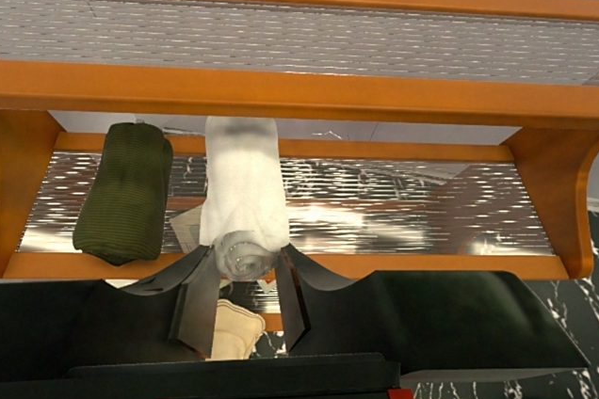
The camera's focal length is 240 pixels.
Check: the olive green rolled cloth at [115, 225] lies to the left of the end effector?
Yes.
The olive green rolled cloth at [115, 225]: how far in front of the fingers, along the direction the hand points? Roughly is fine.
Something like 1 centimeter.
